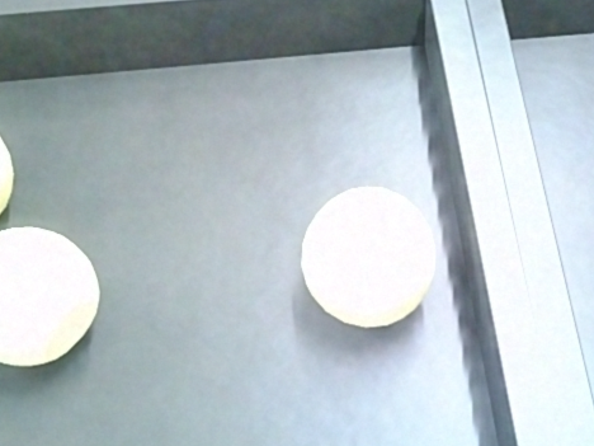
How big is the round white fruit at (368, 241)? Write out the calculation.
True size ≈ 8.5 cm
Edges: (368, 188), (368, 326)
Size in pixels = 326 − 188 = 138 px
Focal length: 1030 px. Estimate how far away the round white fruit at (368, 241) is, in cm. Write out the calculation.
Depth = focal length × true size / size in pixels = 1030 × 8.5 / 138 = 63.4 cm
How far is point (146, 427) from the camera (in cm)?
63.3
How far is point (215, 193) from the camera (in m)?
0.725
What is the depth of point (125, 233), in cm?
70.6
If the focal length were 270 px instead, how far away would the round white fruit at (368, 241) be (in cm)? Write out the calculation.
Depth = focal length × true size / size in pixels = 270 × 8.5 / 138 = 16.6 cm
